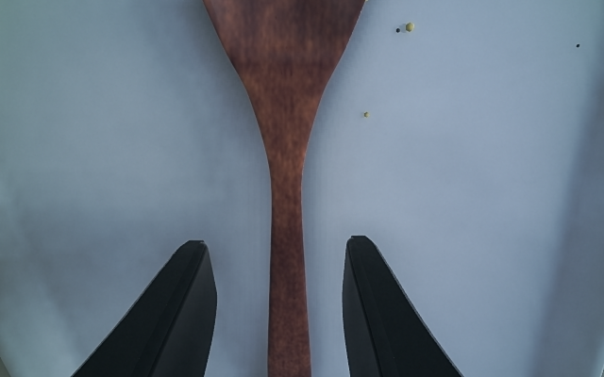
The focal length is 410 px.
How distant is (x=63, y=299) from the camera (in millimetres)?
136

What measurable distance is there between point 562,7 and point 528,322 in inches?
3.93

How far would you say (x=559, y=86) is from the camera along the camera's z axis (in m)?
0.11

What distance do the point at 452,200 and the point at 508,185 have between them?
16 mm

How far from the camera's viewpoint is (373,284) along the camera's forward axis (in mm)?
76

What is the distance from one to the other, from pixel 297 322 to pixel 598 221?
0.303 ft

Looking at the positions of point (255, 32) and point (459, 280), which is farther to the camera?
point (459, 280)

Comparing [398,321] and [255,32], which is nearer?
[398,321]

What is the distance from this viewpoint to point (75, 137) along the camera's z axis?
11.2 centimetres

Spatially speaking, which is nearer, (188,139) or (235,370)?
(188,139)

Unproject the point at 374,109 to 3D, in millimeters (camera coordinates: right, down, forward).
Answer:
(19, -21, 109)

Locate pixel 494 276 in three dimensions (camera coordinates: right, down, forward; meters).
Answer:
(0.062, 0.028, 0.132)

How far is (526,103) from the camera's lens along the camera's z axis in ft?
0.35

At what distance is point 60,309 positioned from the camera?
0.452 feet

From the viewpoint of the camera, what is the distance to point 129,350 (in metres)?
0.06

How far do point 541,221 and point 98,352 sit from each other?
0.395 ft

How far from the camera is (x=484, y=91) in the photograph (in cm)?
10.7
